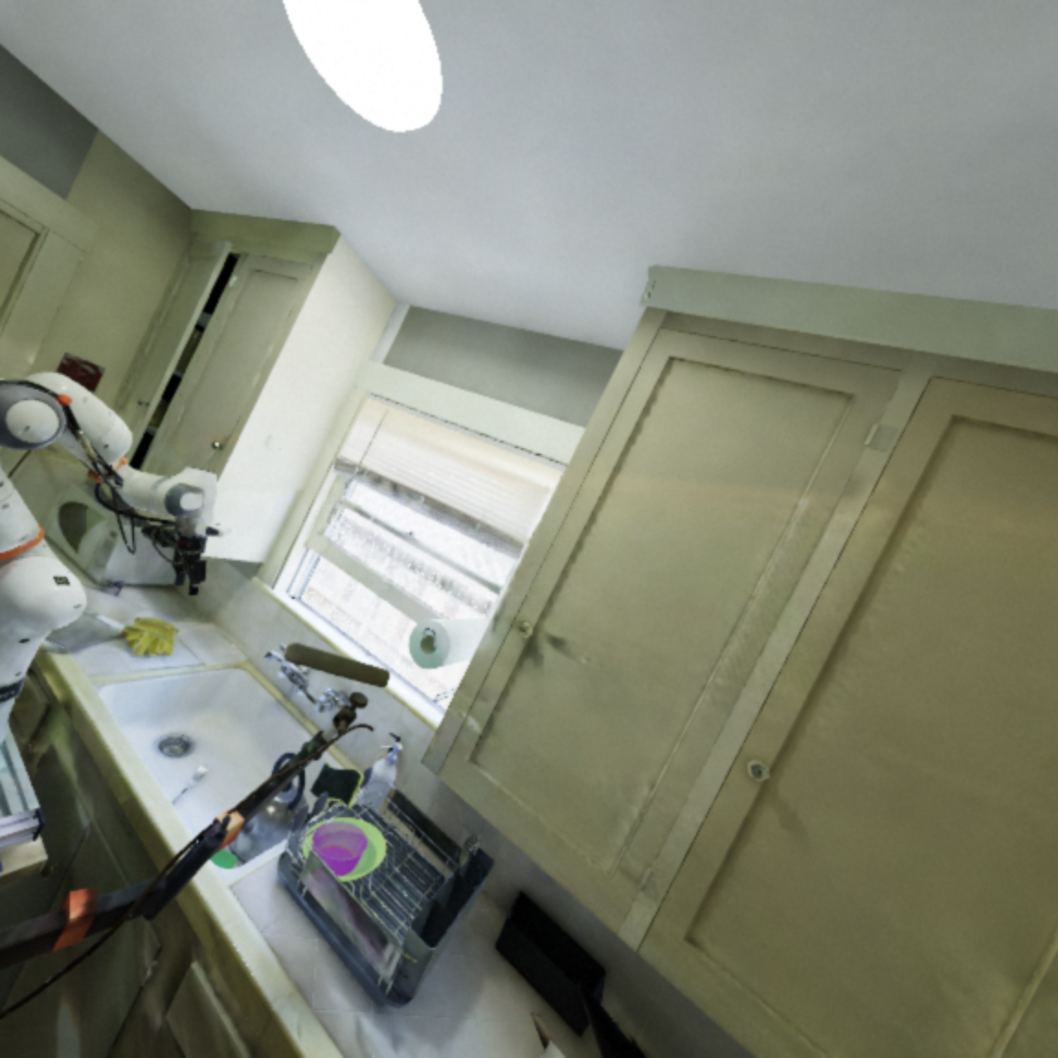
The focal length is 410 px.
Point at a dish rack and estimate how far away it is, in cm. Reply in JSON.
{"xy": [399, 895], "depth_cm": 93.8}
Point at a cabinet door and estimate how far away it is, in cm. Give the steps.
Location: (676, 463)
Endpoints: (524, 853), (781, 351)
Size in pixels = √((781 − 524)² + (853 − 351)²) = 564 px
Real size ≈ 108.1 cm
Distance from the camera = focal length × real size ÷ size in pixels = 410 × 108.1 ÷ 564 = 78.6 cm
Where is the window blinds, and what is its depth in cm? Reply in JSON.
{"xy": [388, 439], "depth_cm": 153.7}
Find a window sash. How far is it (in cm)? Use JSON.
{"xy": [337, 553], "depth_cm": 161.1}
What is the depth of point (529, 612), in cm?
87.9
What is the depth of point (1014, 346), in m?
0.632
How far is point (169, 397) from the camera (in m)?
1.953
